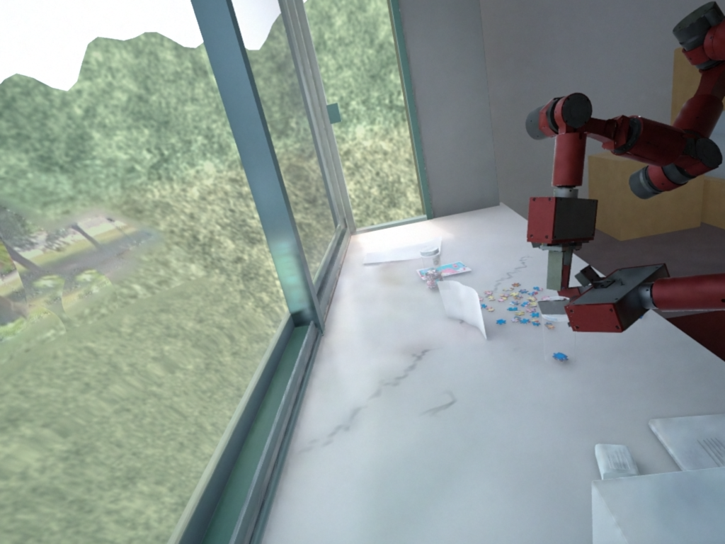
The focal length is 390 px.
the curled picture sheet at (462,306) z distance from camera (centimeters) = 93
depth order the clear jar at (432,267) vs point (680,163) - farther = clear jar at (432,267)
the white paper sheet at (408,250) or point (709,127) in front = point (709,127)
camera range to point (685,375) (centimeters) = 64
point (413,364) distance from lens (centimeters) = 83
viewer distance to point (413,305) (centimeters) = 108
point (538,343) depth estimate (centimeters) = 80
